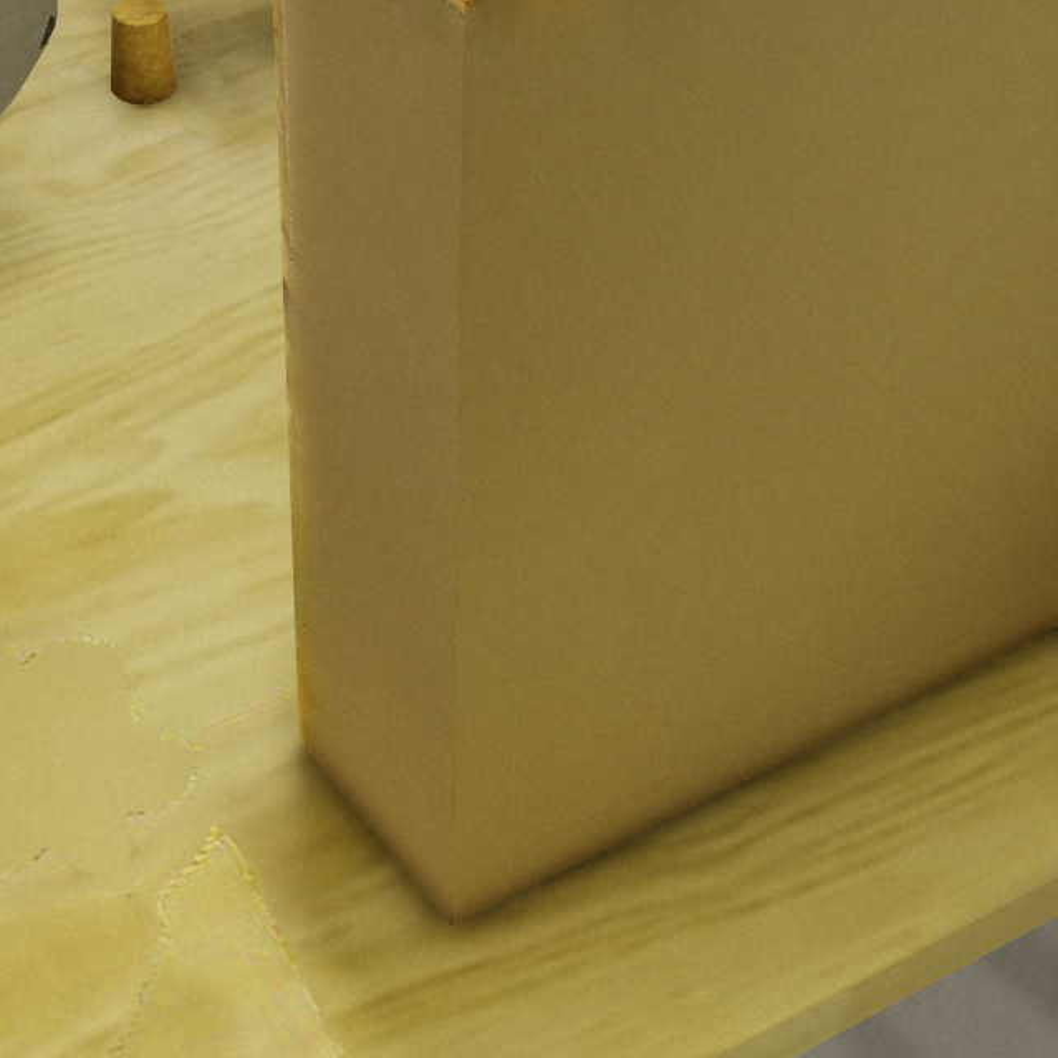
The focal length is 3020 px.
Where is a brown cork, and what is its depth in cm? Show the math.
Location: (144, 55)
Endpoints: (110, 50), (173, 50)
Apparent size = 173 − 110 = 63 px
Actual size ≈ 2.0 cm
Distance = focal length × actual size / apparent size = 3020 × 2.0 / 63 = 95.9 cm
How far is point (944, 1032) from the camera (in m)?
1.629
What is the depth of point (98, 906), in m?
0.743
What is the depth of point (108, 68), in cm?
101.4
